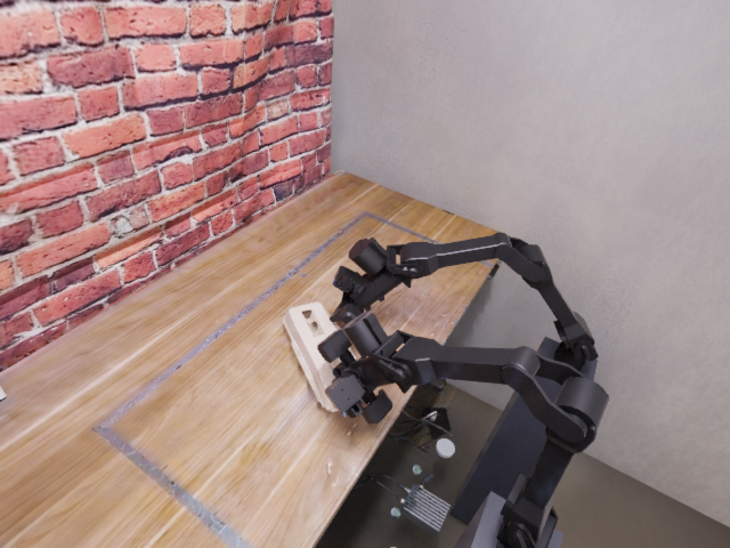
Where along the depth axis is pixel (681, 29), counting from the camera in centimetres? 110.0 cm
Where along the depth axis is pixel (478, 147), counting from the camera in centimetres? 149.6 cm
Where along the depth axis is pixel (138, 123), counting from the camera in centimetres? 98.3 cm
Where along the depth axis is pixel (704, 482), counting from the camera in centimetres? 169.8 cm
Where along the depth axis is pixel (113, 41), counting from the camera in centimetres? 87.2 cm
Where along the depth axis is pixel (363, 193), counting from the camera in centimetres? 168.8 cm
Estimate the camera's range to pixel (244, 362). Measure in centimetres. 100.6 cm
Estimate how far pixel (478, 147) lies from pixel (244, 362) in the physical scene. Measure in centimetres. 104.2 cm
